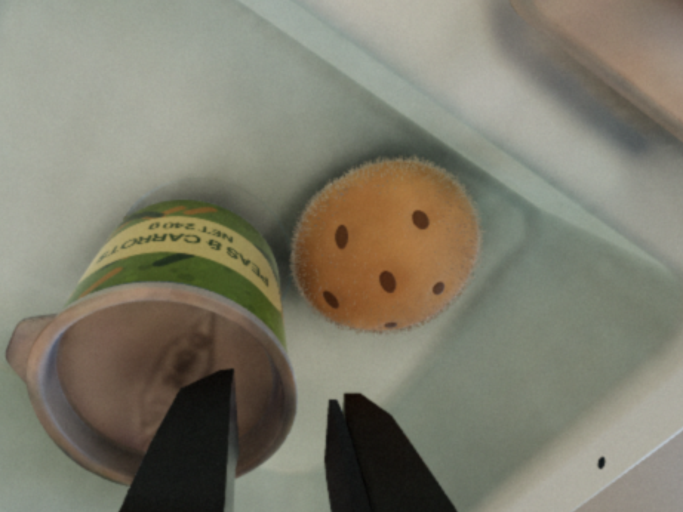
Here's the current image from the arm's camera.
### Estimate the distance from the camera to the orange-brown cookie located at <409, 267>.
Estimated at 137 millimeters.

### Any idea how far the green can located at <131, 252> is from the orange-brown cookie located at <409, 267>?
Around 75 millimeters, point to point.

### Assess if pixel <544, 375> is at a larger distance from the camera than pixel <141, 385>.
Yep

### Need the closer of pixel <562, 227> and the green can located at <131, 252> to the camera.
That would be the green can located at <131, 252>.

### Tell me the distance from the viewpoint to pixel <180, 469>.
Approximately 80 millimeters.

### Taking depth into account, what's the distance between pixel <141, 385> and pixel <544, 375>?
It's about 118 millimeters.

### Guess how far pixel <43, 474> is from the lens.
Pixel <43, 474> sits about 147 millimeters away.

